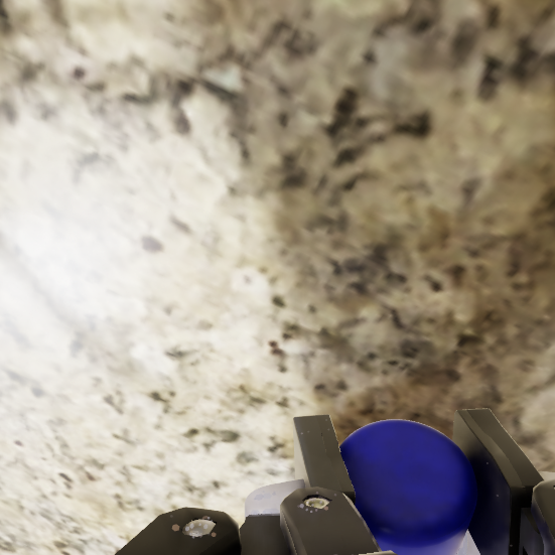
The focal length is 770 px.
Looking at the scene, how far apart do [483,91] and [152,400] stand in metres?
0.128

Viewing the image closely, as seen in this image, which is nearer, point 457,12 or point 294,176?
point 457,12

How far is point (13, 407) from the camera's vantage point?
0.237m

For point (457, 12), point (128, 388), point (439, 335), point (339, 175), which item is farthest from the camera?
point (128, 388)

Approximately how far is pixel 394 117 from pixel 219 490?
0.472ft

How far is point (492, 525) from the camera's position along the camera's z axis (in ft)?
0.462

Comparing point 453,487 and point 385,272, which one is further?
point 385,272

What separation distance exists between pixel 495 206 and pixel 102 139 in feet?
0.266

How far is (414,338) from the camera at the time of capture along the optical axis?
0.587 ft

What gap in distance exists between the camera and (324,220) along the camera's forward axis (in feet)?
0.532

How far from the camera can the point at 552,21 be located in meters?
0.126

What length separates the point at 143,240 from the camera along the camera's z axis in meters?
0.178

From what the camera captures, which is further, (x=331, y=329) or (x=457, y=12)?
(x=331, y=329)

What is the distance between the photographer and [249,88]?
146 mm

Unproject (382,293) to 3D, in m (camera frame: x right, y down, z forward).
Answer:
(0.023, 0.004, 0.172)

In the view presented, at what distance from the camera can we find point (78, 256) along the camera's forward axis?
0.611ft

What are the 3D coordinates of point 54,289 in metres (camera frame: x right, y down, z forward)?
(-0.057, 0.003, 0.196)

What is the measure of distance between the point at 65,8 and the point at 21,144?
0.035 m

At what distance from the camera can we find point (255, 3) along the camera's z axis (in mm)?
135

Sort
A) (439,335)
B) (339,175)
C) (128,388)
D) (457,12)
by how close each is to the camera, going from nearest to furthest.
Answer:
(457,12), (339,175), (439,335), (128,388)

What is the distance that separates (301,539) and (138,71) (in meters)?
0.092

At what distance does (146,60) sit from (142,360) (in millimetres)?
88

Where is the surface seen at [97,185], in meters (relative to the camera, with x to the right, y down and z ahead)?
(-0.040, -0.020, 0.170)
